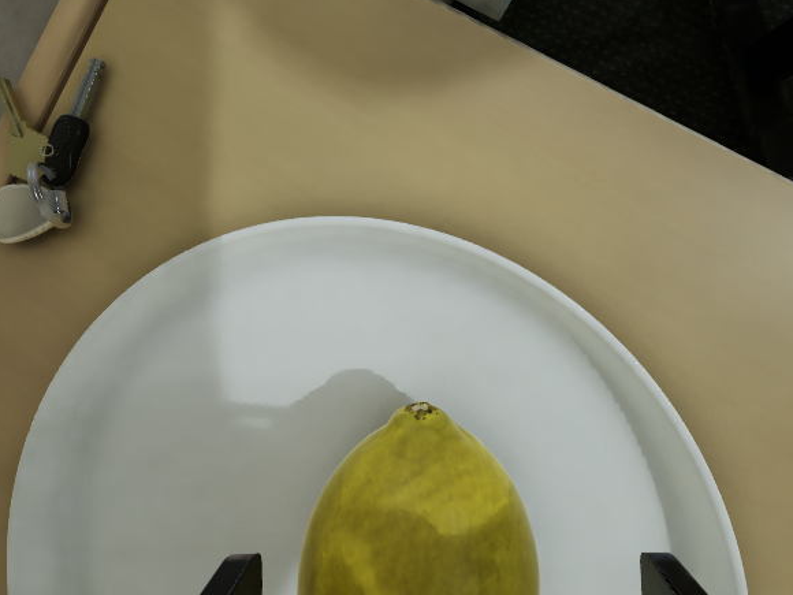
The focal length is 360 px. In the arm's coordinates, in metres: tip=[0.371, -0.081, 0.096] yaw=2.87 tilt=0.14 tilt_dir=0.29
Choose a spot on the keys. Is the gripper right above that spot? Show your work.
Keys: pixel (33, 207)
Going straight down, the gripper lands at: (455, 465)
Error right in the picture ≈ -0.184 m
Error up in the picture ≈ 0.094 m
Picture right, in the arm's axes = (cos(yaw), sin(yaw)) = (cos(2.87), sin(2.87)) = (-0.963, 0.268)
Picture up, in the arm's axes = (-sin(yaw), cos(yaw)) = (-0.268, -0.963)
Move = error right · picture right + error up · picture up = -0.184 · (-0.963, 0.268) + 0.094 · (-0.268, -0.963) = (0.152, -0.140) m
Goal = tip + move = (0.371, -0.081) + (0.152, -0.140) = (0.523, -0.221) m
Distance to move = √(0.152² + (-0.140)²) = 0.207 m
Lined up (within 0.02 m)? 0.207 ≥ 0.02, so no
